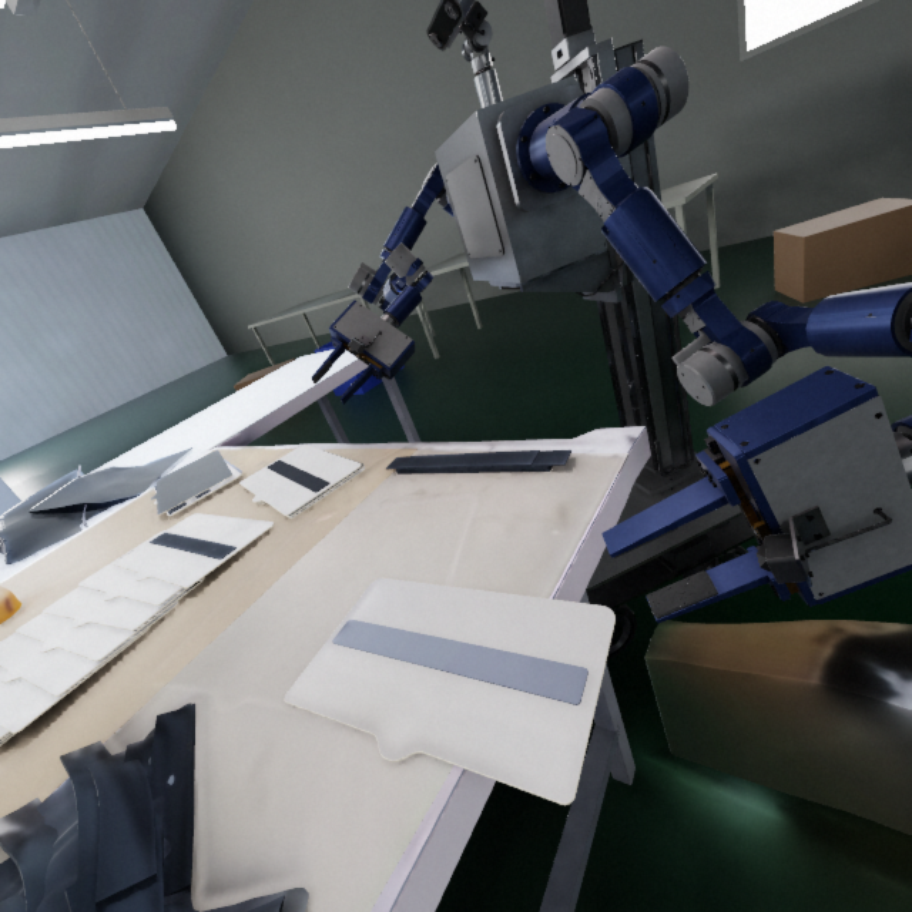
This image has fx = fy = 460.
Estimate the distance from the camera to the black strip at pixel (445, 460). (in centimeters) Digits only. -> 73.3
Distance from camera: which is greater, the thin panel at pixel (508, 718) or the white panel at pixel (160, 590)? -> white panel
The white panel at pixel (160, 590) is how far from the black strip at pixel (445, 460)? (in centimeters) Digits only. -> 45.9
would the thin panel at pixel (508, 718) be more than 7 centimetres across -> yes
